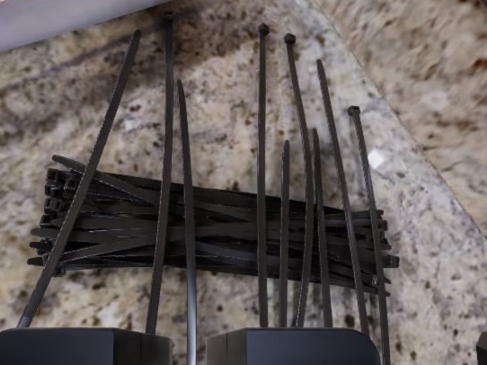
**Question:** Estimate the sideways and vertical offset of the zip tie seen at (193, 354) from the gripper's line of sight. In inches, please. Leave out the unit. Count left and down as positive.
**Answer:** (-0.1, 0.5)

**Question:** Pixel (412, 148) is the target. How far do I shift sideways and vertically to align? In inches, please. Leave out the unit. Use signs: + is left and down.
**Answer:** (-6.4, -4.2)

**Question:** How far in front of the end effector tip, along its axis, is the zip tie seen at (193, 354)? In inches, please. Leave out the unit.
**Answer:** 1.1

